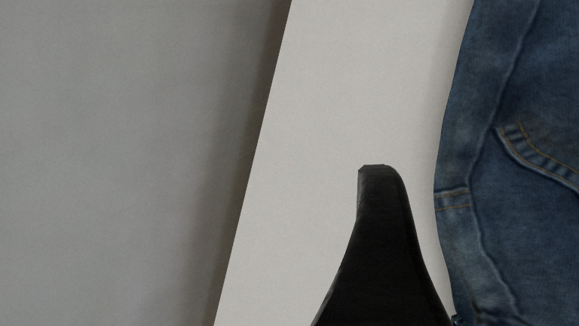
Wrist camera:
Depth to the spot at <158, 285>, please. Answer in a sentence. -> The range from the camera to the spot at <158, 285> is 37 centimeters.
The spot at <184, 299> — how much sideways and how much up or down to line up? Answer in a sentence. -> Before approaching the spot at <184, 299>, the arm must first move 11 centimeters left and 22 centimeters down.
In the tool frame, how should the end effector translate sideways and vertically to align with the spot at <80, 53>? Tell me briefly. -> It's 13 centimeters left and 3 centimeters down.
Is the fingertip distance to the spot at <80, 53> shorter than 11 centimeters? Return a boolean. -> false
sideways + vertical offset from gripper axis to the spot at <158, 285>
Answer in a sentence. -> It's 12 centimeters left and 19 centimeters down in the gripper's frame.
